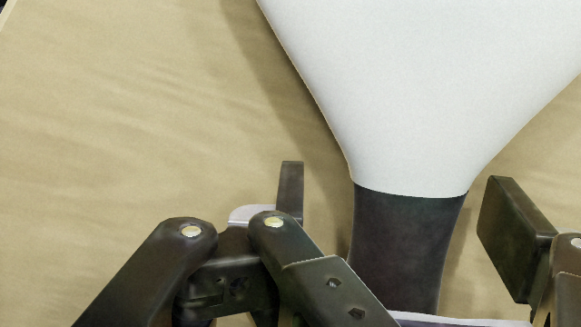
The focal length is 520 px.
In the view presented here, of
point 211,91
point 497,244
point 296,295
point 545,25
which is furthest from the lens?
point 211,91

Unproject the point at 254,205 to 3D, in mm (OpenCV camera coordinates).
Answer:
(-10, 11, 140)

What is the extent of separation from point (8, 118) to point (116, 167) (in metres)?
0.041

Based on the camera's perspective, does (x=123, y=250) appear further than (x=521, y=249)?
Yes

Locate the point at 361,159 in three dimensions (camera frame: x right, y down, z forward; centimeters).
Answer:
(2.1, -0.1, 15.3)

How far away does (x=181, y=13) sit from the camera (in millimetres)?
169

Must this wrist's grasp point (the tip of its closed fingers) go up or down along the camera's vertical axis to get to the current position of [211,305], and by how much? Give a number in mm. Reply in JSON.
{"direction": "down", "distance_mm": 24}

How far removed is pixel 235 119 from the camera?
183 millimetres

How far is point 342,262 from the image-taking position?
0.100 metres

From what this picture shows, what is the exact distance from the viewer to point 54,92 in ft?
0.597

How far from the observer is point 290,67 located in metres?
0.174

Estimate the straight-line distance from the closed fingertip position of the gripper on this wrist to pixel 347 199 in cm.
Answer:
2.5

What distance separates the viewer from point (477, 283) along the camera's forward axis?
0.205 meters

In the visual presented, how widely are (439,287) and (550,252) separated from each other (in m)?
0.057

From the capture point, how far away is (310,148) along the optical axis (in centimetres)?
18.6

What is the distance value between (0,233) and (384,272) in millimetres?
150

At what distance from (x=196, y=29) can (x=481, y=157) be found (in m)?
0.097

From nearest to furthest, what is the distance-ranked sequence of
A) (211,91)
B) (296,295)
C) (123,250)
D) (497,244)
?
(296,295)
(497,244)
(211,91)
(123,250)

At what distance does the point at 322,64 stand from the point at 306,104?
0.038 meters

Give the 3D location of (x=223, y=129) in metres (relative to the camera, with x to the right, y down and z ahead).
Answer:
(-0.023, -0.012, 0.184)

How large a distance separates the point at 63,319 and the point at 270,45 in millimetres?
147

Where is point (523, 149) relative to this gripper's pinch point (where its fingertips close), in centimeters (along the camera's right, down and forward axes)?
(4.8, -1.4, 1.0)

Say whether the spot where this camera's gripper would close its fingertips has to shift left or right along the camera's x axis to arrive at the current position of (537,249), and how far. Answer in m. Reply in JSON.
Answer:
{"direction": "right", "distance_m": 0.030}

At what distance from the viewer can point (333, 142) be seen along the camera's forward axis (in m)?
0.184

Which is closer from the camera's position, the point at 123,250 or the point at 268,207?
the point at 268,207

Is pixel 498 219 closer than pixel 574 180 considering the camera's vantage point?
Yes

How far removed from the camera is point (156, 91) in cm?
18.0
